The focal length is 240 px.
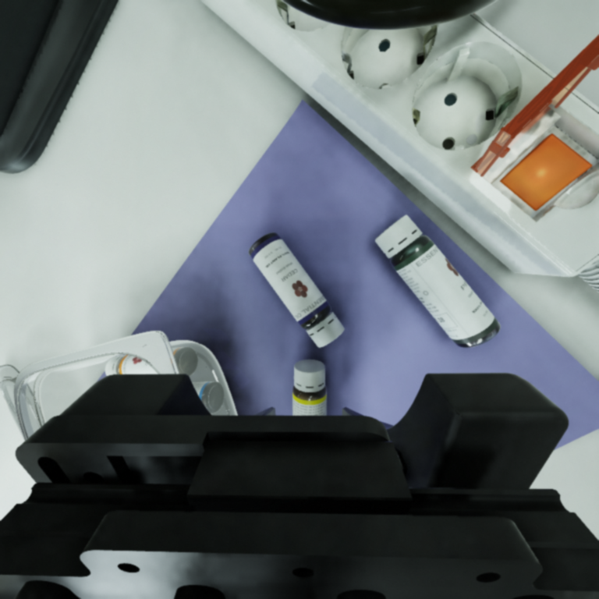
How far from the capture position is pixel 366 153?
14.4 centimetres

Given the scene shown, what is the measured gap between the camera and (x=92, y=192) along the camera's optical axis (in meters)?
0.20

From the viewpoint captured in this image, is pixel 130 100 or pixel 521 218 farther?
pixel 130 100

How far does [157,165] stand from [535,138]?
228 millimetres

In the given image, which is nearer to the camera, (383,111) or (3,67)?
(383,111)

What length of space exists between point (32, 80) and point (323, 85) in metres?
0.25

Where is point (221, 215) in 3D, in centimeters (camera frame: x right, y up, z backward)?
(-5.8, 6.2, -17.5)

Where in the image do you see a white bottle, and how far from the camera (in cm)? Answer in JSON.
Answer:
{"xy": [305, 309], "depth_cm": 14.4}

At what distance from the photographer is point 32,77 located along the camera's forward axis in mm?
191

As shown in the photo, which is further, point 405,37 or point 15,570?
point 405,37

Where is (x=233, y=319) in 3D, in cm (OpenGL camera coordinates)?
(-5.2, -1.6, -18.5)

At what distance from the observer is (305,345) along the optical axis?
173 millimetres

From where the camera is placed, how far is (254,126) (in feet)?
0.52

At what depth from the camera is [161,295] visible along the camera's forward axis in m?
0.20

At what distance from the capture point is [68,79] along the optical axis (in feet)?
0.61

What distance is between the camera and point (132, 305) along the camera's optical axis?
21.3 cm

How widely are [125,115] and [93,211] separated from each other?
0.08m

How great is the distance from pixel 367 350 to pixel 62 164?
0.30 m
